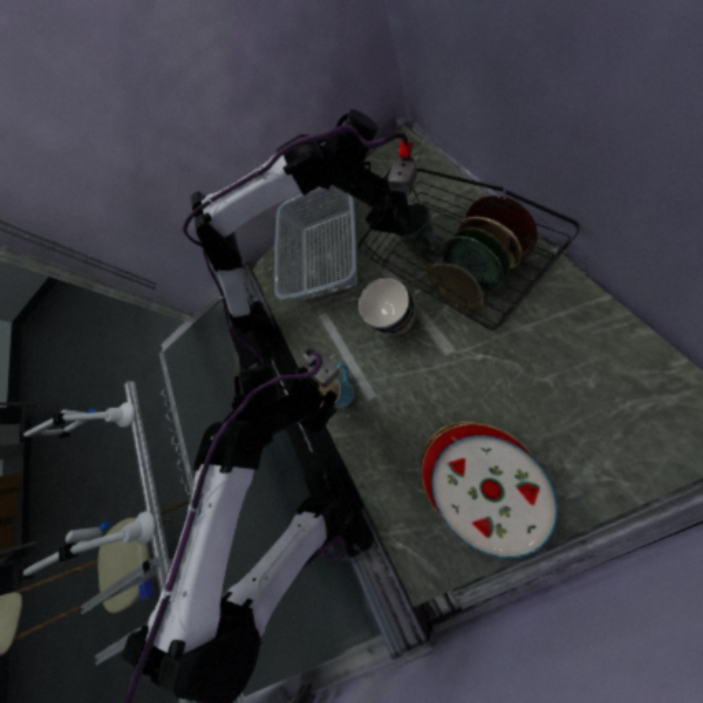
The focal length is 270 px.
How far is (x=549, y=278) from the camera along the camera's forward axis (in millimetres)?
602

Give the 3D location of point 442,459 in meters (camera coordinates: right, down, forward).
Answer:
(0.189, 0.224, 0.555)

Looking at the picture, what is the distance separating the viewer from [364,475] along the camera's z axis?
68.0 cm

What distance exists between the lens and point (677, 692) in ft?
0.94

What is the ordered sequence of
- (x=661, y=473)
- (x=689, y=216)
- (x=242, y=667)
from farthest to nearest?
(x=661, y=473), (x=689, y=216), (x=242, y=667)

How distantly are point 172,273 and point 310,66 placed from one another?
2.416ft

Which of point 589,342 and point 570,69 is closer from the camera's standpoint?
point 570,69

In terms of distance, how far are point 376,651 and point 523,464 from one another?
52.7 cm

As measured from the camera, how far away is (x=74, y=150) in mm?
599

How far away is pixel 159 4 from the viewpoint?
50.4 centimetres

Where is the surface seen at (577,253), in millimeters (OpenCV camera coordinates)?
(493, -214, 584)

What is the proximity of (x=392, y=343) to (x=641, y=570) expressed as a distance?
61.4 centimetres

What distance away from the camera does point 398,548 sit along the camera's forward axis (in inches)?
24.12

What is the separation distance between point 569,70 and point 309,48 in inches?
23.32

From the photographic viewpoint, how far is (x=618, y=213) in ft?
1.47

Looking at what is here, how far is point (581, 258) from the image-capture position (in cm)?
58.2

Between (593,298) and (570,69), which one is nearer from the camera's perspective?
(570,69)
